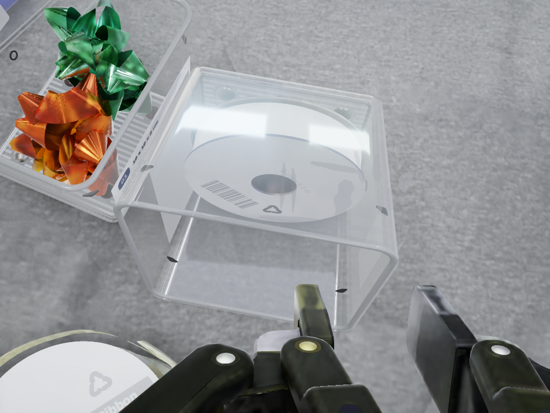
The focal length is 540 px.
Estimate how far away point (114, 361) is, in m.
0.22
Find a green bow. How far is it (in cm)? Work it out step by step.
Position in the image: (92, 45)
Edges: (67, 7), (119, 112)
Size in pixels = √((119 − 67)² + (112 − 7)²) = 117 px
True size ≈ 5.5 cm
Depth = focal length × true size / size in pixels = 540 × 5.5 / 117 = 25.4 cm
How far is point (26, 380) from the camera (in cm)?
21.4
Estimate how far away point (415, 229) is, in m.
0.29
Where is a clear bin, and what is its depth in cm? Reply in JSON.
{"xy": [224, 231], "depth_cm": 27.9}
